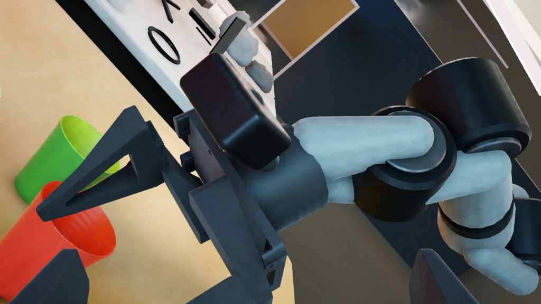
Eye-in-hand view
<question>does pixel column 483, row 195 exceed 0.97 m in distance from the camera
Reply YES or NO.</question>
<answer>NO.</answer>
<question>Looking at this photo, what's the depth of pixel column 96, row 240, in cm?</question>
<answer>47.1 cm.</answer>
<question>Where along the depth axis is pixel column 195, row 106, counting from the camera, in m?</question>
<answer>0.228 m.</answer>
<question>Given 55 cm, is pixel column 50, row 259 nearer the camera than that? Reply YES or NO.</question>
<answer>YES.</answer>
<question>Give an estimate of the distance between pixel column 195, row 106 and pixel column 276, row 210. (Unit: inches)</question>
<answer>3.7 in.</answer>
